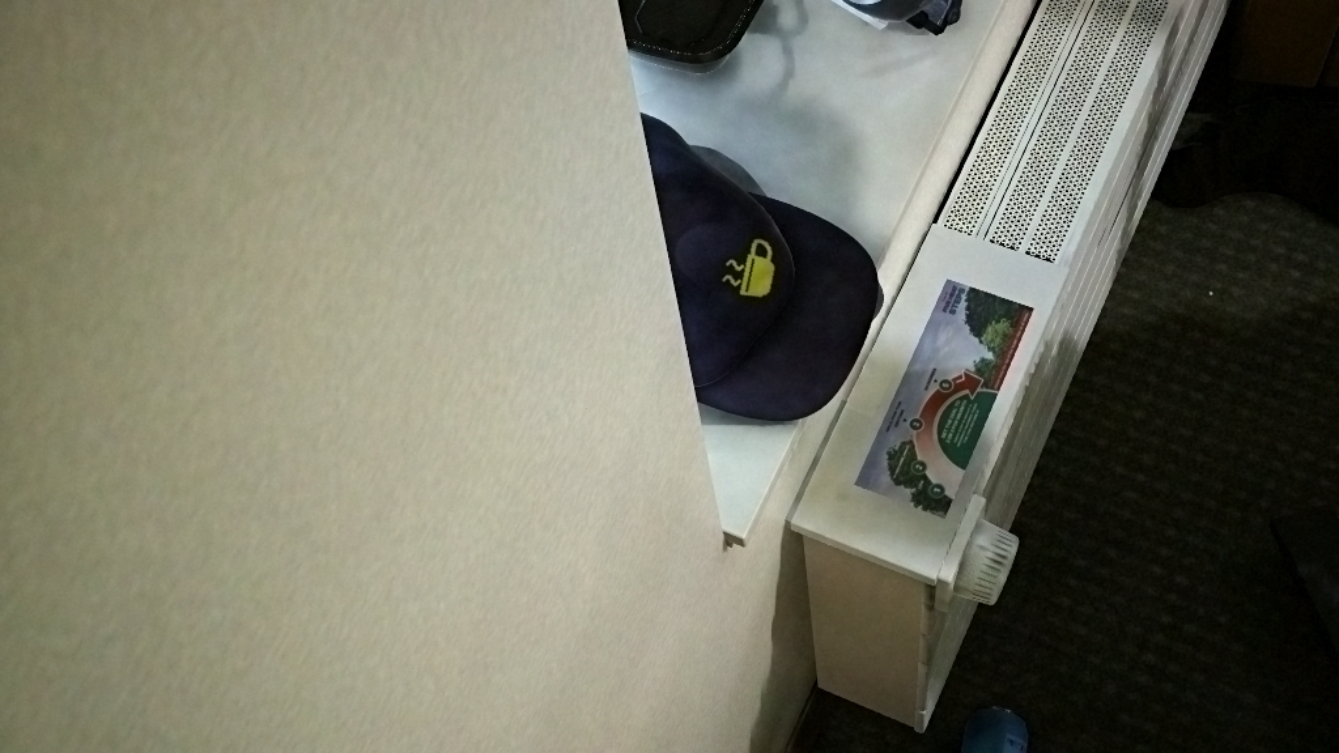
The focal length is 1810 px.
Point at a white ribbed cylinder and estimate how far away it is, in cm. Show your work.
Position in the image: (991, 540)
Endpoints: (971, 599), (1000, 528)
Apparent size = √((1000 − 971)² + (599 − 528)²) = 77 px
True size ≈ 6.1 cm
Distance from the camera = focal length × true size / apparent size = 1810 × 6.1 / 77 = 143.4 cm
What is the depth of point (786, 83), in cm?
142.3
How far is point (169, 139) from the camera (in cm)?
49.0
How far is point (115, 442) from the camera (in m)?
0.517
